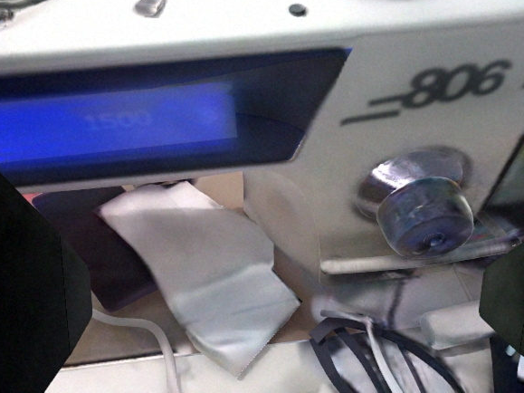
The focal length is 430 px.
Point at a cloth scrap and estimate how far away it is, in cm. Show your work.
Pixel: (196, 280)
Endpoints: (162, 295), (257, 223)
Apparent size = sqrt((257 - 162)**2 + (295 - 223)**2) = 119 px
True size ~ 9.5 cm
Depth = focal length * true size / apparent size = 430 * 9.5 / 119 = 34.3 cm
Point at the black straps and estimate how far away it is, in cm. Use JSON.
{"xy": [328, 369], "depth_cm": 28.1}
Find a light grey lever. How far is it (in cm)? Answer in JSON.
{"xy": [327, 266], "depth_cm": 25.4}
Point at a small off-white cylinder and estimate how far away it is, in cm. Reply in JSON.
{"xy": [458, 330], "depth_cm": 27.4}
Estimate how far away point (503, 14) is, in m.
0.17
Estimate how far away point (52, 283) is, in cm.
7.7
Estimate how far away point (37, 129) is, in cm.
18.9
